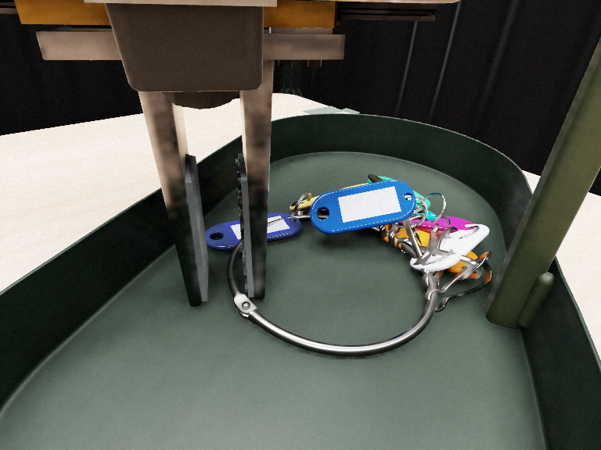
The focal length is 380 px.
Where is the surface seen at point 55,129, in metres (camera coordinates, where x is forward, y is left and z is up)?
(0.296, 0.191, 0.075)

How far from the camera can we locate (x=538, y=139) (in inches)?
48.40

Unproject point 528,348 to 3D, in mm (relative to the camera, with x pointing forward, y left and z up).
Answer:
(132, -79, -43)

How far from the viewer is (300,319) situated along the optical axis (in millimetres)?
140

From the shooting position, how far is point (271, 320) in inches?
5.45

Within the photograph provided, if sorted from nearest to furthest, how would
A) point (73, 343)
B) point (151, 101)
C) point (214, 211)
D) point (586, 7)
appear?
point (151, 101), point (73, 343), point (214, 211), point (586, 7)

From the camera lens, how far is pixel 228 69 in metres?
0.066

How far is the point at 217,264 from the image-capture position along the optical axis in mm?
164

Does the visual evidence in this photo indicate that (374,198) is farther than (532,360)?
Yes

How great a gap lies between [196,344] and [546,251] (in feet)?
0.391

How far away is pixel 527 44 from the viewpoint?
1142mm

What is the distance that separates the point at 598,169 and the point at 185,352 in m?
0.136

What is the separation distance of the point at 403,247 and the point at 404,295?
29mm

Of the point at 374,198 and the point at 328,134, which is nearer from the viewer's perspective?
the point at 374,198

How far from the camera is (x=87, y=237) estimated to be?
0.416 feet

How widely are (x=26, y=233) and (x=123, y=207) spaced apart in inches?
1.73

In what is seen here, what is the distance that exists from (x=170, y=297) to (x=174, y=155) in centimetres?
6.0

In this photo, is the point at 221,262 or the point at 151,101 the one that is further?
the point at 221,262

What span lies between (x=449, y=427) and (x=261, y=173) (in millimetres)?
93

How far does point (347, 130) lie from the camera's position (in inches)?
10.81

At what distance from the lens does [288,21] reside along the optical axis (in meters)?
0.096

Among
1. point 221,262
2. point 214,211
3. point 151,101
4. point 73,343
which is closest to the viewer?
point 151,101

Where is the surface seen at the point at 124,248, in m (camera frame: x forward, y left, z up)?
(0.145, 0.067, -0.009)
